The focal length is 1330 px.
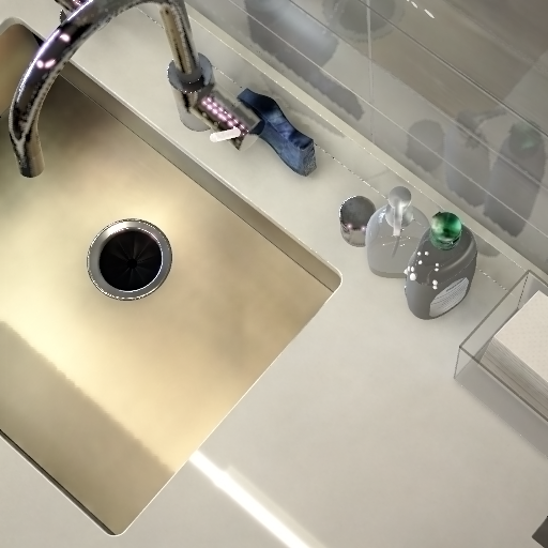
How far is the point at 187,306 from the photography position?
5.712 feet

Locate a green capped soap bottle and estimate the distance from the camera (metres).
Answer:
[438,288], 1.410 metres

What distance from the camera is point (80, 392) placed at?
1.716 meters

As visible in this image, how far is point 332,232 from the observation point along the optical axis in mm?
1572

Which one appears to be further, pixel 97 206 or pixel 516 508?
pixel 97 206

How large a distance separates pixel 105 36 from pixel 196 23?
0.168 meters

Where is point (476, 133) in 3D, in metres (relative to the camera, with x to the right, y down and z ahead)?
(0.191, -0.132, 1.254)

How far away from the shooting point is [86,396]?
1714 mm

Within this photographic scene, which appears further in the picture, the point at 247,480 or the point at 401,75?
the point at 247,480

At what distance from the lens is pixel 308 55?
1.411 m

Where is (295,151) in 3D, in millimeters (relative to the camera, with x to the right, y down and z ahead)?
(25, -142, 1550)

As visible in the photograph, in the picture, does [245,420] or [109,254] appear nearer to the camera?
[245,420]

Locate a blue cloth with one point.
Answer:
(297, 154)

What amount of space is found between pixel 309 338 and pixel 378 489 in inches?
7.46

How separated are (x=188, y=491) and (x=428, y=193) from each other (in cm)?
42.6

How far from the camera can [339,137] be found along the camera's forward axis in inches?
59.86

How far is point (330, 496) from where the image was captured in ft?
4.848

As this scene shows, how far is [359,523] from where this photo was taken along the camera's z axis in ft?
4.809

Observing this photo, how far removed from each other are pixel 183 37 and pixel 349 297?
355 mm

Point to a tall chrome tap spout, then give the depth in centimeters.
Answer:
(75, 36), 125.3 centimeters
